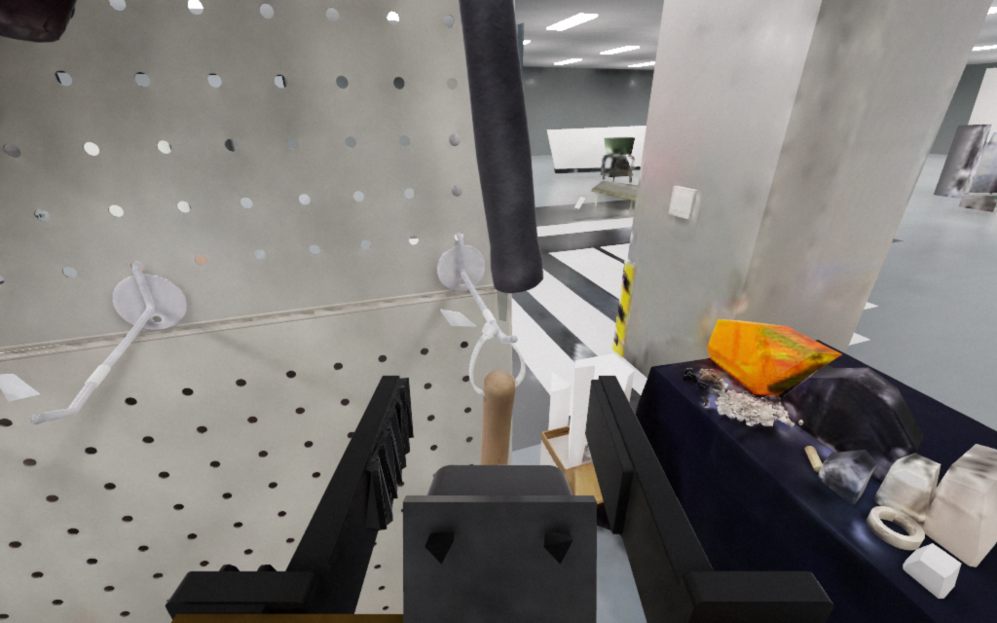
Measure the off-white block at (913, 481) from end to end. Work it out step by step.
Actual span: about 12.3 cm
Endpoints: (899, 510), (926, 458)
Span in the image = sqrt((926 - 899)^2 + (510 - 458)^2) = 59 px
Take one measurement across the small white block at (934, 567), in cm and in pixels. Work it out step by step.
Actual span: about 7.2 cm
Endpoints: (921, 584), (946, 553)
Span in the image = sqrt((946 - 921)^2 + (584 - 553)^2) = 40 px
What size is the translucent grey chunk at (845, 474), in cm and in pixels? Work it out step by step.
Actual span: about 11.3 cm
Endpoints: (833, 490), (865, 450)
Span in the image = sqrt((865 - 833)^2 + (490 - 450)^2) = 51 px
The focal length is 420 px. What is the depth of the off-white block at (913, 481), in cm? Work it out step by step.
Distance = focal length * actual span / span in the image = 420 * 12.3 / 59 = 87.6 cm
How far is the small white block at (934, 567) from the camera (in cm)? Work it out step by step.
Distance = focal length * actual span / span in the image = 420 * 7.2 / 40 = 75.6 cm
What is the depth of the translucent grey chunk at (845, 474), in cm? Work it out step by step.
Distance = focal length * actual span / span in the image = 420 * 11.3 / 51 = 93.1 cm
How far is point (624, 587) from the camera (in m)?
1.433
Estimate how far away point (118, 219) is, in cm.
21.1
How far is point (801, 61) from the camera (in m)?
1.463
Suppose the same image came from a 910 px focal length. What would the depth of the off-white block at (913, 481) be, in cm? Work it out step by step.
Distance = focal length * actual span / span in the image = 910 * 12.3 / 59 = 189.7 cm
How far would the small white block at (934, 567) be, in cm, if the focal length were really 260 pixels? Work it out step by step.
Distance = focal length * actual span / span in the image = 260 * 7.2 / 40 = 46.8 cm
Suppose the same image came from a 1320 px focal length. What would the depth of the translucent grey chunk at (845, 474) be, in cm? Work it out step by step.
Distance = focal length * actual span / span in the image = 1320 * 11.3 / 51 = 292.5 cm
